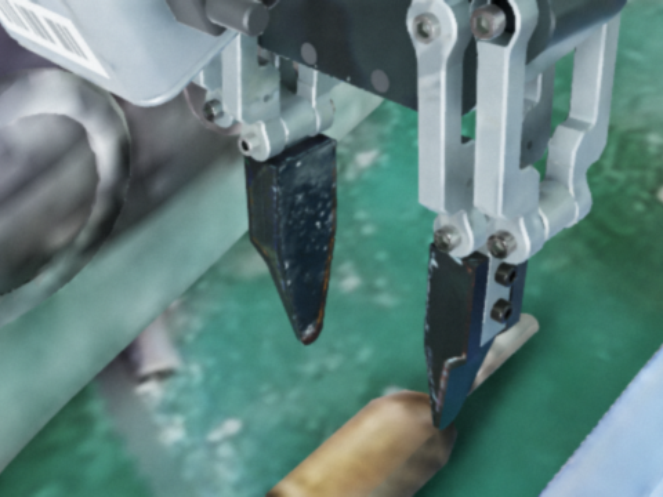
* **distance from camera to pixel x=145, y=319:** 325 mm
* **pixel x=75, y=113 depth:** 261 mm
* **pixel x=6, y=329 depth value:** 281 mm
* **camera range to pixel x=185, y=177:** 317 mm
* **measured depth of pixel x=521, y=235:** 174 mm
